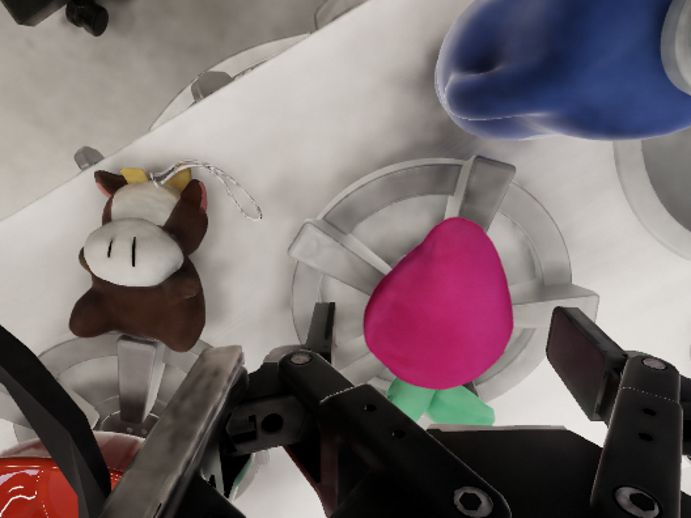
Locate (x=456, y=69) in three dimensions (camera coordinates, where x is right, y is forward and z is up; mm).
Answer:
(34, 144, 58)

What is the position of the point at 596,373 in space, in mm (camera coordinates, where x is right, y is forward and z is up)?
(71, 126, -32)

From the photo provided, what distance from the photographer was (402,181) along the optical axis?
19.2 cm

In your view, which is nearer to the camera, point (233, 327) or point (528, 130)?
point (528, 130)

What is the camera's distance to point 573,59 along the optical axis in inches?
3.74

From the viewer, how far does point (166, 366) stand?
23.4cm

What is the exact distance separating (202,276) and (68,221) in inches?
2.47

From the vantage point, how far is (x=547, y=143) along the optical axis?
0.198 metres

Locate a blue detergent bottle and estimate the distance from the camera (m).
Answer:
[577, 63], 0.095 m

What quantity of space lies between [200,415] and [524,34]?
112 millimetres

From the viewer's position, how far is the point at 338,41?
185 mm

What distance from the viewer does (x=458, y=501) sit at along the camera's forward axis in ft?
0.222

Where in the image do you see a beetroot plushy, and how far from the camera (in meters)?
[453,336], 0.164 meters

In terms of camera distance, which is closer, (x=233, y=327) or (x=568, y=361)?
(x=568, y=361)

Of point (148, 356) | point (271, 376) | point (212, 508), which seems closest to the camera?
point (212, 508)

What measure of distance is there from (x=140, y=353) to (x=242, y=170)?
0.094 metres

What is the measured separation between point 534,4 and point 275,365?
0.110 m

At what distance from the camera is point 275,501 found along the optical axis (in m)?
0.276

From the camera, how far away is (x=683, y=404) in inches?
4.22

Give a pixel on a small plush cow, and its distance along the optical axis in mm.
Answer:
(139, 255), 176 mm
